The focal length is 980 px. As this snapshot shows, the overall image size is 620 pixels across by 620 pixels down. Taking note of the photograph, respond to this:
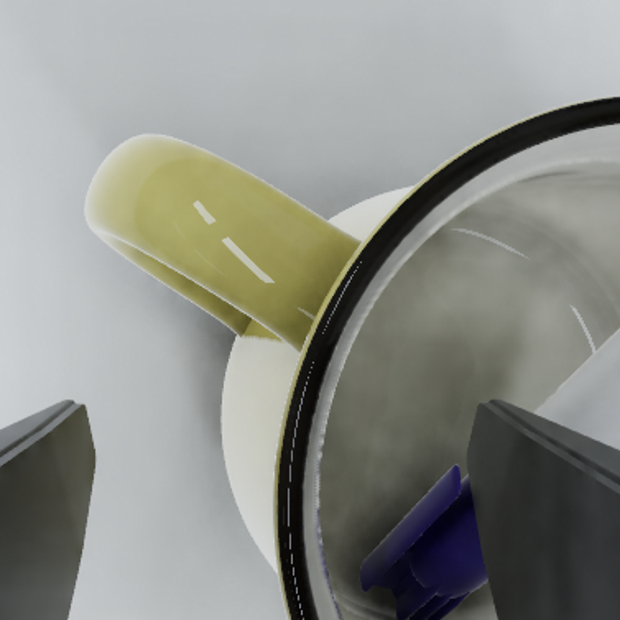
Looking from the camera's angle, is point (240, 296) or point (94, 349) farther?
point (94, 349)

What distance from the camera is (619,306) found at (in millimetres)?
196

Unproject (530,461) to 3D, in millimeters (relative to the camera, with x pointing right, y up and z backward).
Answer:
(21, -15, -95)

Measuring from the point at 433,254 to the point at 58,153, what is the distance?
0.250 feet

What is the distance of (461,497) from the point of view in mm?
166

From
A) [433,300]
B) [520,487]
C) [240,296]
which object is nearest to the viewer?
[520,487]

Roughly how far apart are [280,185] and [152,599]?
0.285ft

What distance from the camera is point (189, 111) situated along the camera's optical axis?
0.193 m

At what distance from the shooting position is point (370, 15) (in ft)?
0.659

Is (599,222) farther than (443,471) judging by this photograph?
No

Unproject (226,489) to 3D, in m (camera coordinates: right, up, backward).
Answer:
(-0.017, -0.036, -0.197)

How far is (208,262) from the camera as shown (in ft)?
0.392

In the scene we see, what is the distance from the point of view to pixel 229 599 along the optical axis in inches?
7.79

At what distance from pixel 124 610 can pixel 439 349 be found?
8.1cm

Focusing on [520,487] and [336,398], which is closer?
[520,487]

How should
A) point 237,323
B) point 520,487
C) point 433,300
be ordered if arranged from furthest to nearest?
point 433,300
point 237,323
point 520,487

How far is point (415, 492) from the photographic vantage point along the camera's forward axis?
0.195 meters

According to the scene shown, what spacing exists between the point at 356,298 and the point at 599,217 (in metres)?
0.077

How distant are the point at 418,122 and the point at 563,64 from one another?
3.5 centimetres

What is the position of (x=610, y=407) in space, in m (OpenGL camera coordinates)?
(0.042, -0.014, -0.139)

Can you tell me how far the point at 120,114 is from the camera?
0.190 m

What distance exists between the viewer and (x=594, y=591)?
0.262 feet
